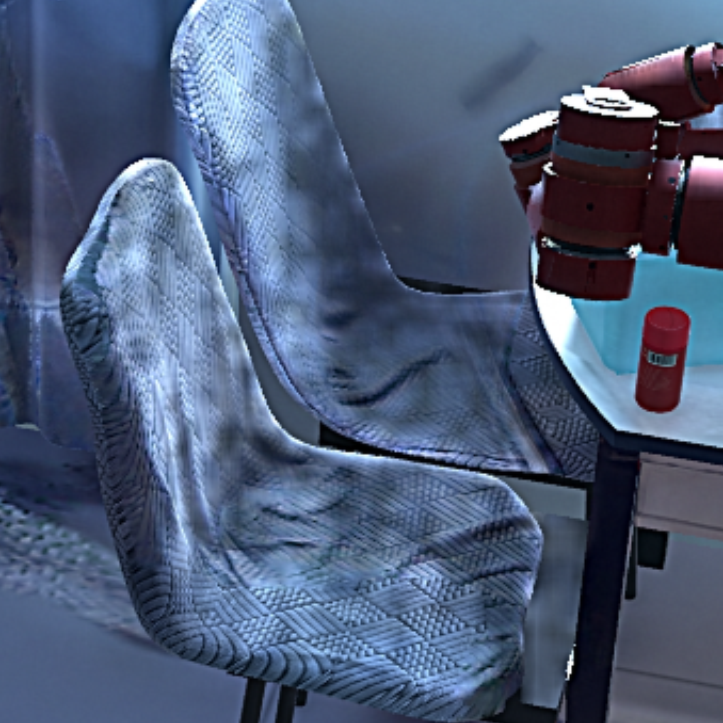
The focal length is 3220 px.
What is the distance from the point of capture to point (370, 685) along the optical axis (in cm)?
341.1

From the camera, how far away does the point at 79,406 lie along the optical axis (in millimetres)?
4246

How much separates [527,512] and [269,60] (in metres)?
0.629

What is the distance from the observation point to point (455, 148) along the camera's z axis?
4.144 m

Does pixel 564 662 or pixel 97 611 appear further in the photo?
pixel 97 611

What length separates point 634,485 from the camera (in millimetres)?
3372

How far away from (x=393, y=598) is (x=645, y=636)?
0.794 metres

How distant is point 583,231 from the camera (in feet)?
9.026

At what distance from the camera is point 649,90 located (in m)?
3.015

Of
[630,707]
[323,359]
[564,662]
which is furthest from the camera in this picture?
[630,707]

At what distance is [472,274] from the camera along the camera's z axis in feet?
13.920

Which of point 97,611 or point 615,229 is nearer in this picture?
point 615,229

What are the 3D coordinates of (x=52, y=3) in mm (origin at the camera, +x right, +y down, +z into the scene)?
(-376, -436, 3922)

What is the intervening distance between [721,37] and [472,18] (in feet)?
1.026

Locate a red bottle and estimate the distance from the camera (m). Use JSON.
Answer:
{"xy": [651, 387], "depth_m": 3.320}

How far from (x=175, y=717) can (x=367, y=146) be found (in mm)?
776

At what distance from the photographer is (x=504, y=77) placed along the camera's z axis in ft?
13.364

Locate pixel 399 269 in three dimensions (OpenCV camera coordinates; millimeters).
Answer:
(51, -121, 4264)

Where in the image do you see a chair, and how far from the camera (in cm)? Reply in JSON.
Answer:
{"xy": [497, 399], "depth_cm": 385.0}
